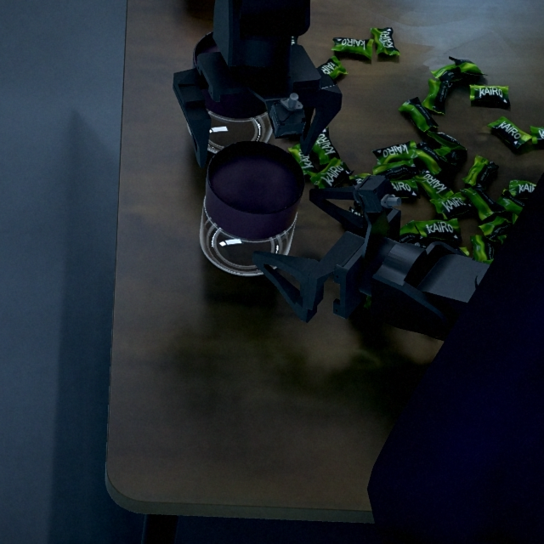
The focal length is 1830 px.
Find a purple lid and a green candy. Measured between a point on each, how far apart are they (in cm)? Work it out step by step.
Purple lid: pixel (255, 195), depth ≈ 172.7 cm
Green candy: pixel (335, 175), depth ≈ 186.6 cm
Gap across the image ≈ 8.5 cm
Depth gap = 186.6 - 172.7 = 13.9 cm
Distance = √(gap across the image² + depth gap²) = √(8.5² + 13.9²) = 16.3 cm
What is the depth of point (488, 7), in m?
2.078
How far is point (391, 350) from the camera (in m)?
1.745
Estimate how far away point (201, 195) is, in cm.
184.0
